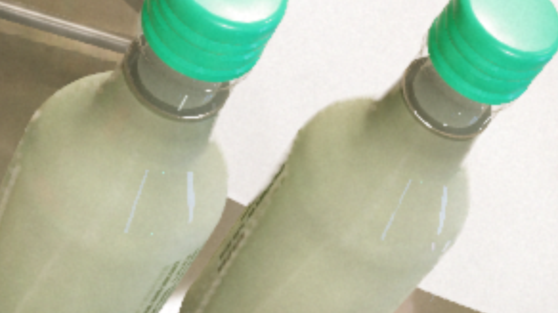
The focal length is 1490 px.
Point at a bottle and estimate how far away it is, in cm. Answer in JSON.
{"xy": [73, 260], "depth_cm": 32.8}
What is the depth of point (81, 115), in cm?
31.9
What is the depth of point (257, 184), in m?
0.476
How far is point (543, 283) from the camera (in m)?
0.482
